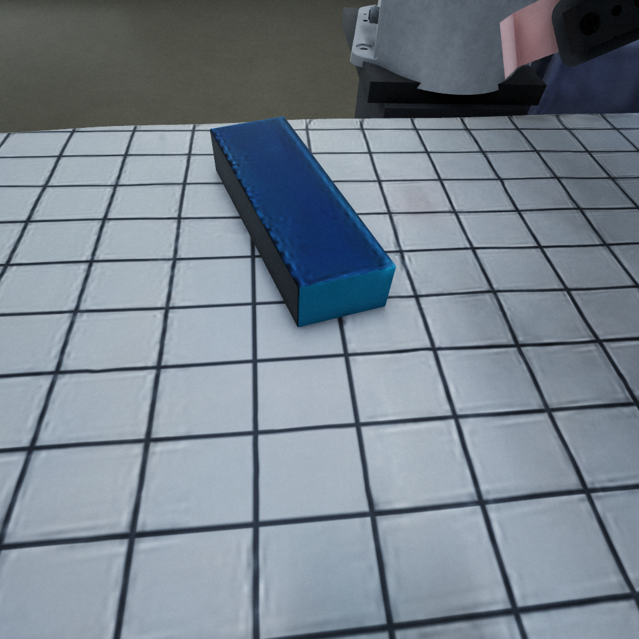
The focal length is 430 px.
Along the viewing direction, how far away is the spot at (x=374, y=73)? -> ~401 millimeters
Which is closer to the camera if you compare the spot at (x=232, y=514) and the blue box at (x=323, y=305)? -> the spot at (x=232, y=514)
Quick one: the spot at (x=375, y=554) nearer the lens than the spot at (x=566, y=108)? Yes or no? -> yes
How far is the blue box at (x=323, y=305) from the spot at (x=469, y=136)? -> ~243 millimeters
Is the spot at (x=469, y=136) farther from the camera than the spot at (x=589, y=242), or is it the other way around? -> the spot at (x=469, y=136)
